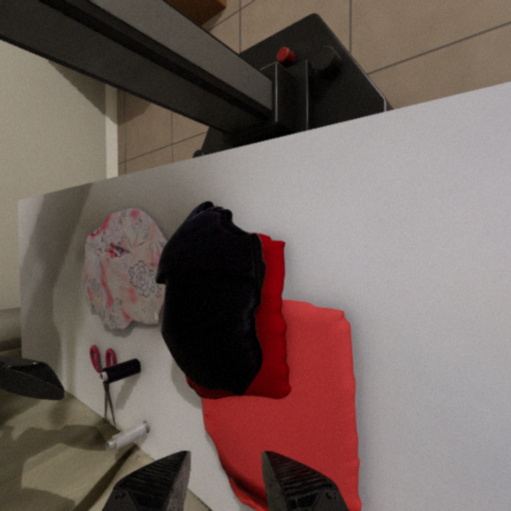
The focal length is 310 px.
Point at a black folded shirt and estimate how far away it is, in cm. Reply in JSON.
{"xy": [217, 284], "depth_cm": 28.2}
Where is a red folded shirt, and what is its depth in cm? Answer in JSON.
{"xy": [267, 317], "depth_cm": 27.2}
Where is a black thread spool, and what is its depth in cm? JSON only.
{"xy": [119, 370], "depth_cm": 44.4}
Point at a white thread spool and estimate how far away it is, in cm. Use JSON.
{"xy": [129, 437], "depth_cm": 43.6}
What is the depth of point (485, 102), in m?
0.20
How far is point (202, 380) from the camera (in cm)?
31.4
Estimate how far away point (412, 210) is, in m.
0.23
